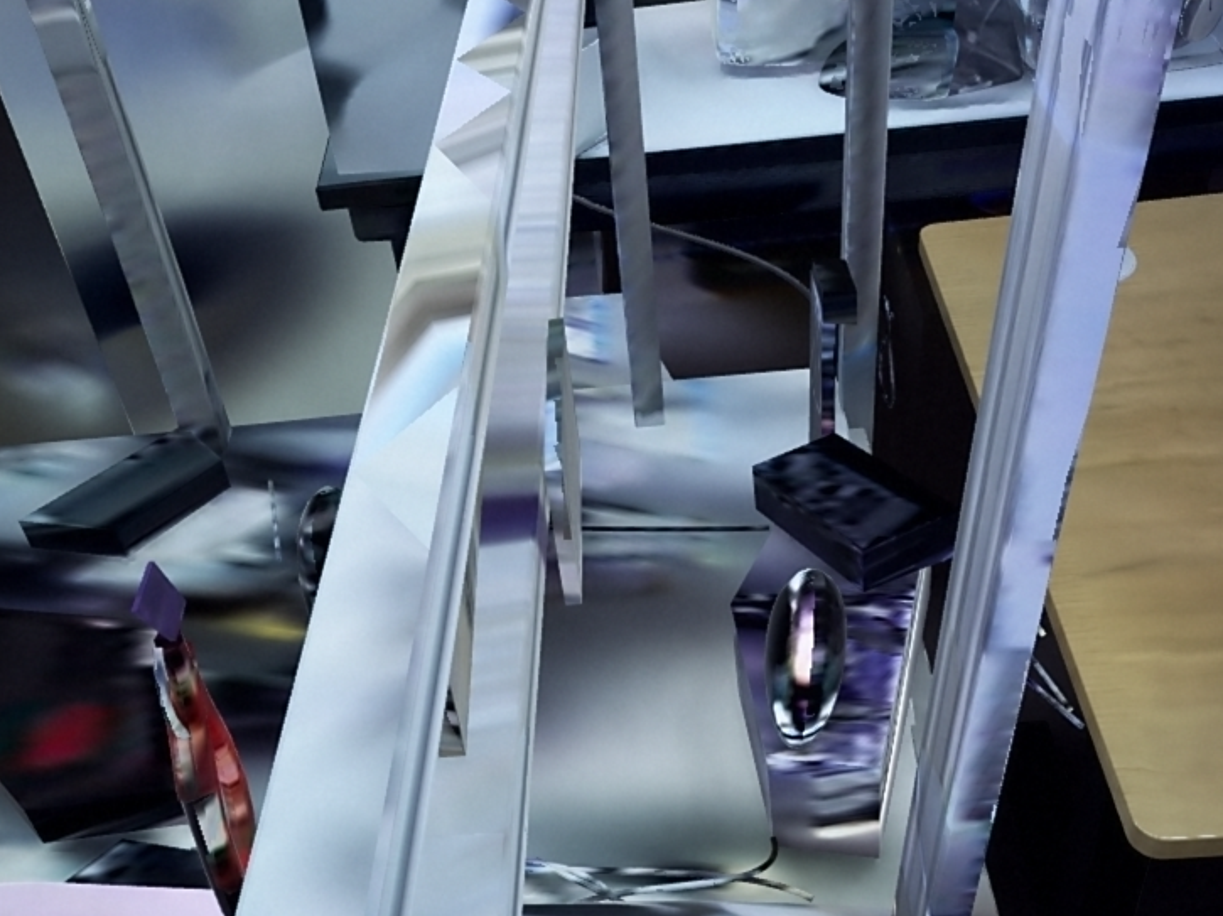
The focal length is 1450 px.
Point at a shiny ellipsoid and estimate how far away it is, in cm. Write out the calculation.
Pixel: (798, 699)
Opposite edges: (795, 747), (813, 568)
Size in the image = sqrt((813 - 795)^2 + (747 - 568)^2) = 180 px
Physical size: about 12.9 cm
Distance from the camera = focal length * physical size / size in the image = 1450 * 12.9 / 180 = 103.9 cm
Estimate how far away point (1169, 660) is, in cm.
103.2
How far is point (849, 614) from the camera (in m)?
1.108
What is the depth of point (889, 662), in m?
1.066
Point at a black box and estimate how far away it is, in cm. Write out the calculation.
Pixel: (866, 542)
Opposite edges: (765, 460), (934, 564)
Size in the image = sqrt((934 - 765)^2 + (564 - 460)^2) = 198 px
Physical size: about 15.7 cm
Distance from the camera = focal length * physical size / size in the image = 1450 * 15.7 / 198 = 115.0 cm
